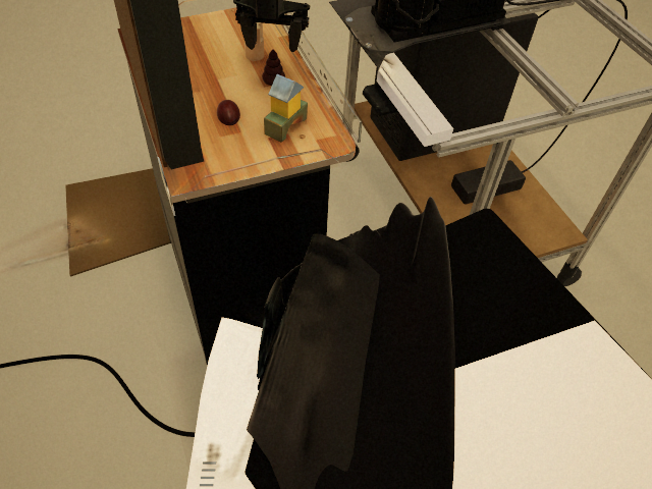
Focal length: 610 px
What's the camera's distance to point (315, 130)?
Point (315, 130) is at a depth of 837 mm.
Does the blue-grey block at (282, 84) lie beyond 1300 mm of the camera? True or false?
False
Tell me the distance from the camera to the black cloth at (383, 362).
From the lens, the black cloth at (383, 362) is about 640 mm away.
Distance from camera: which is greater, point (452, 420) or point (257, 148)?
Comparing point (452, 420) with point (257, 148), the object at greater depth is point (257, 148).
